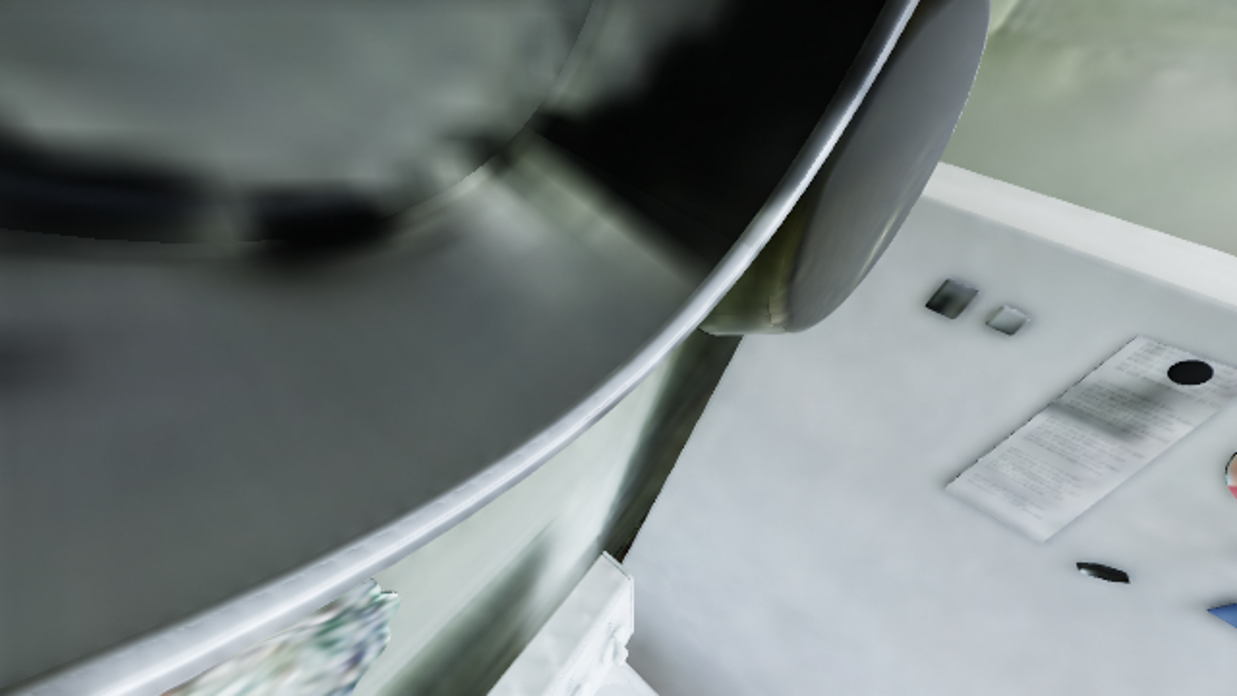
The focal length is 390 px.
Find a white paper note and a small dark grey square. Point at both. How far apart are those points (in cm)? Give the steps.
White paper note: pixel (1085, 464), depth: about 37.3 cm
Small dark grey square: pixel (957, 298), depth: about 37.9 cm
Gap in the image plane: about 19.6 cm
Depth gap = 37.9 - 37.3 = 0.6 cm
Distance = sqrt(gap in the image plane^2 + depth gap^2) = sqrt(19.6^2 + 0.6^2) = 19.6 cm
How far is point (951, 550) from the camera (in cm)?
48.3
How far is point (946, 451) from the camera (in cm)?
44.4
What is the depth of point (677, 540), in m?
0.797
